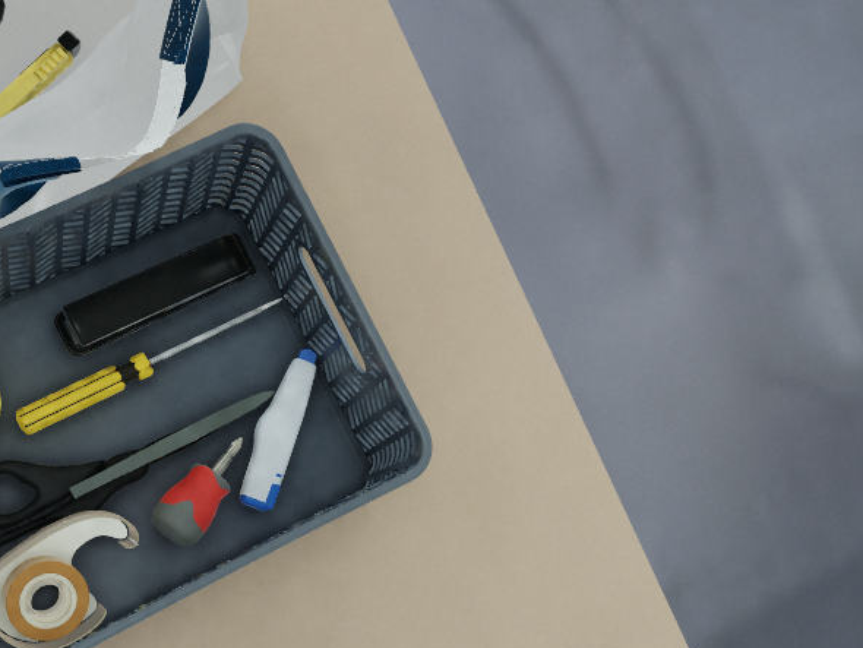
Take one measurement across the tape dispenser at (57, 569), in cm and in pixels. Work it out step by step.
True size ≈ 6.8 cm
Edges: (34, 534), (96, 627)
Size in the image = √((96 − 34)² + (627 − 534)²) = 112 px
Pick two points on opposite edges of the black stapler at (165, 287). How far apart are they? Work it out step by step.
True size ≈ 12.7 cm
Edges: (60, 336), (247, 251)
Size in the image = √((247 − 60)² + (336 − 251)²) = 205 px
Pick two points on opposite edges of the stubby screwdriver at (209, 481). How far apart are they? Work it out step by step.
True size ≈ 7.8 cm
Edges: (166, 536), (242, 441)
Size in the image = √((242 − 166)² + (536 − 441)²) = 122 px
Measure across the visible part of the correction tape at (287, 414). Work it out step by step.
True size ≈ 10.8 cm
Edges: (251, 507), (303, 349)
Size in the image = √((303 − 251)² + (507 − 349)²) = 166 px
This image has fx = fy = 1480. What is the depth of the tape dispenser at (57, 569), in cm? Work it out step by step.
Distance from the camera = focal length × true size ÷ size in the image = 1480 × 6.8 ÷ 112 = 89.9 cm
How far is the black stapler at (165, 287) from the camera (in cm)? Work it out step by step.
Distance from the camera = focal length × true size ÷ size in the image = 1480 × 12.7 ÷ 205 = 91.7 cm
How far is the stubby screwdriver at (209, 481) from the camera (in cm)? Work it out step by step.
Distance from the camera = focal length × true size ÷ size in the image = 1480 × 7.8 ÷ 122 = 94.6 cm
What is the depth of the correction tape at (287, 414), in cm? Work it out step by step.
Distance from the camera = focal length × true size ÷ size in the image = 1480 × 10.8 ÷ 166 = 96.3 cm
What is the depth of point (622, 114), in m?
2.08
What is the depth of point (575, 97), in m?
2.06
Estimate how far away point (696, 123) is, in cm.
212.0
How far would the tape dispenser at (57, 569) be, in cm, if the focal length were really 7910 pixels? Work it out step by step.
Distance from the camera = focal length × true size ÷ size in the image = 7910 × 6.8 ÷ 112 = 480.2 cm
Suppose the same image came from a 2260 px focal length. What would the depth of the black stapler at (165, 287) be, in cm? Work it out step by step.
Distance from the camera = focal length × true size ÷ size in the image = 2260 × 12.7 ÷ 205 = 140.0 cm
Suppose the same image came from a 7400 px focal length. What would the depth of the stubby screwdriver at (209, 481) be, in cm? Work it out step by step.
Distance from the camera = focal length × true size ÷ size in the image = 7400 × 7.8 ÷ 122 = 473.1 cm
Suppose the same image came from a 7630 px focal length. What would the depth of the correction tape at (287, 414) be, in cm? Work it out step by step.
Distance from the camera = focal length × true size ÷ size in the image = 7630 × 10.8 ÷ 166 = 496.4 cm
